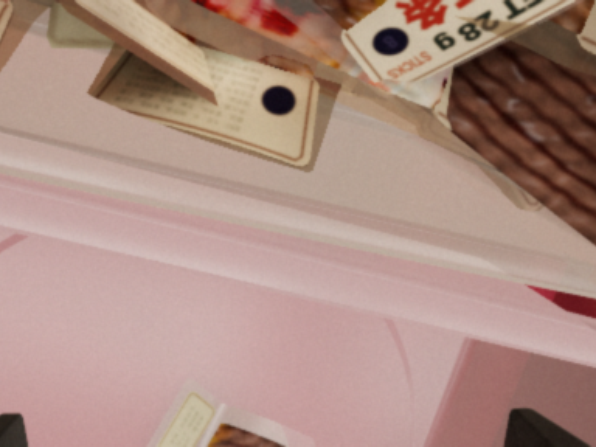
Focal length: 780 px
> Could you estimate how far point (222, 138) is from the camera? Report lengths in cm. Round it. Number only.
22
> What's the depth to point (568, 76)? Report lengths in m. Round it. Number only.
0.23
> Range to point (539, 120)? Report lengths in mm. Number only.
235
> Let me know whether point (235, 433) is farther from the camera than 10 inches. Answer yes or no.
yes
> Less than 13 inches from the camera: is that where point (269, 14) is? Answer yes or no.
yes
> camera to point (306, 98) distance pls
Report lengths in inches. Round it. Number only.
9
